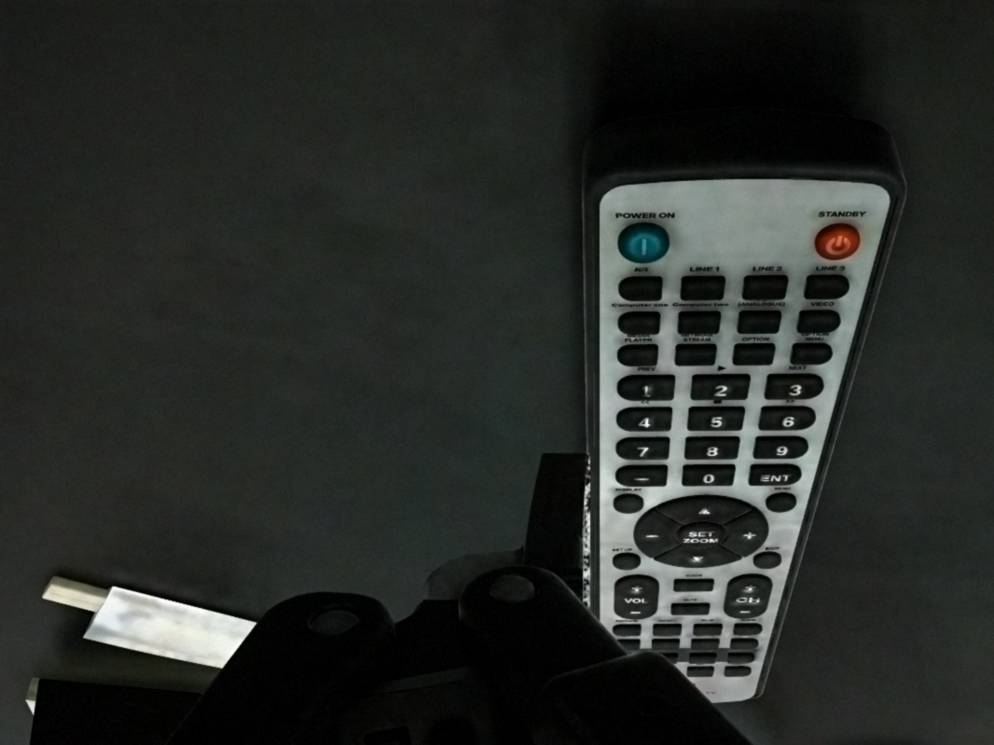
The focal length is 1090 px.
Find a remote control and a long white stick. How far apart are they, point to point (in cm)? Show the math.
Remote control: pixel (756, 285), depth: about 18.0 cm
Long white stick: pixel (136, 613), depth: about 30.7 cm
Offset in the image plane: about 17.7 cm
Depth offset = 30.7 - 18.0 = 12.7 cm
Distance = sqrt(offset in the image plane^2 + depth offset^2) = sqrt(17.7^2 + 12.7^2) = 21.8 cm
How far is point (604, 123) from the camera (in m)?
0.181
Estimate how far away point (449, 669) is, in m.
0.113
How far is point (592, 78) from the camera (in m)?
0.174
